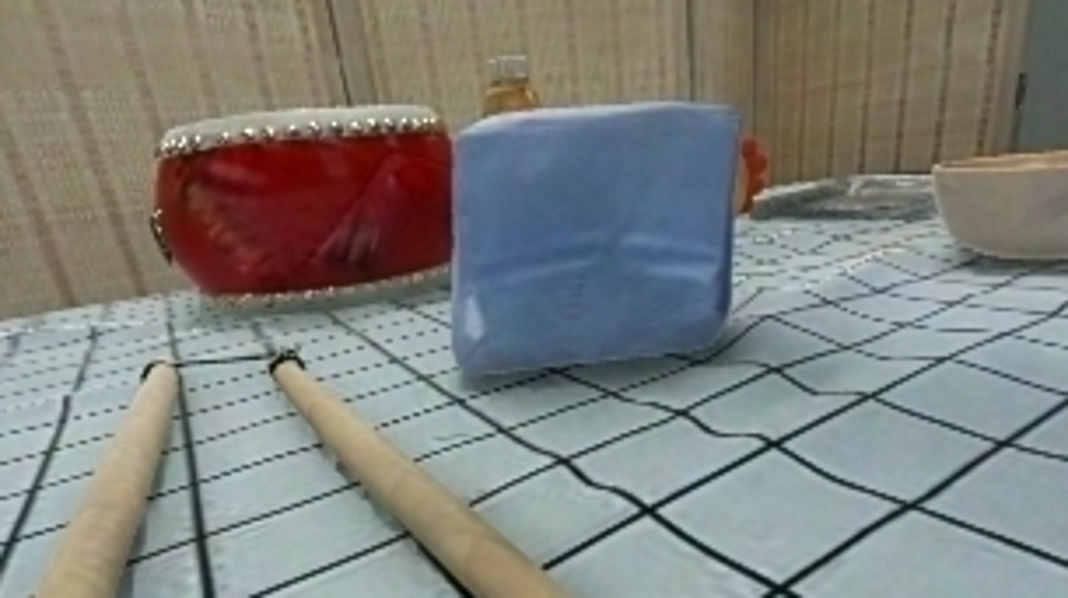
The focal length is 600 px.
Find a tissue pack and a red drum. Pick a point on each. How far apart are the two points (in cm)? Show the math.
Tissue pack: pixel (534, 260), depth: about 23.0 cm
Red drum: pixel (285, 243), depth: about 38.8 cm
Offset in the image plane: about 17.1 cm
Depth offset = 38.8 - 23.0 = 15.8 cm
Straight-line distance = sqrt(offset in the image plane^2 + depth offset^2) = sqrt(17.1^2 + 15.8^2) = 23.3 cm
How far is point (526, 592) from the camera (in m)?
0.112
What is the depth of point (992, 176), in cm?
32.7
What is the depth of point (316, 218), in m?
0.385
